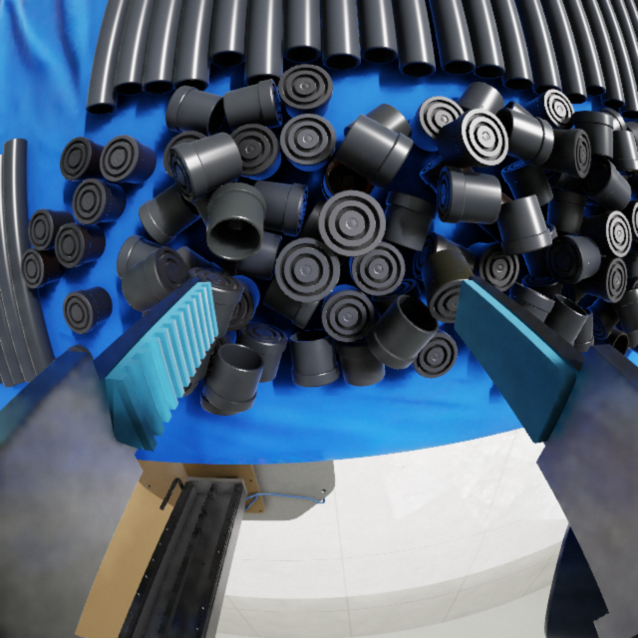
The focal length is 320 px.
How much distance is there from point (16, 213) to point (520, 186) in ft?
1.303

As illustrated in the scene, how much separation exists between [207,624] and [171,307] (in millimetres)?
534

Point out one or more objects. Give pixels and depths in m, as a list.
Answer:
- tube [27,308]: 0.200 m
- cap [90,313]: 0.192 m

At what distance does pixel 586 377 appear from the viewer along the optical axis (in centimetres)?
3.8

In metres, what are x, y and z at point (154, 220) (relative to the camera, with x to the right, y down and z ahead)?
(-0.102, -0.061, 0.175)

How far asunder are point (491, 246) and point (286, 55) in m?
0.186

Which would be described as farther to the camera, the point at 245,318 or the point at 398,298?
the point at 245,318

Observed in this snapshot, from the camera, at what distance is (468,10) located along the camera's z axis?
0.141 m

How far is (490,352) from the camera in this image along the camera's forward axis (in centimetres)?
6.7

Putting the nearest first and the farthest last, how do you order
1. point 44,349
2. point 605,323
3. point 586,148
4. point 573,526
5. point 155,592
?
point 573,526, point 586,148, point 605,323, point 44,349, point 155,592

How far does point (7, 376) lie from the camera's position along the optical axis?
219mm

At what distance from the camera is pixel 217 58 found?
0.543 feet

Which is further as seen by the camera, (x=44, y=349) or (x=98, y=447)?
(x=44, y=349)

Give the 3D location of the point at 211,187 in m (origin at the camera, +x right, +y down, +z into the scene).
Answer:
(-0.056, -0.069, 0.153)

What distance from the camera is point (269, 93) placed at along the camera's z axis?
0.154 m

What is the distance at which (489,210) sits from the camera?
150 mm

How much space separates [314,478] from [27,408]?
2.443ft

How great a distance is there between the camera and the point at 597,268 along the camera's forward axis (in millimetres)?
159
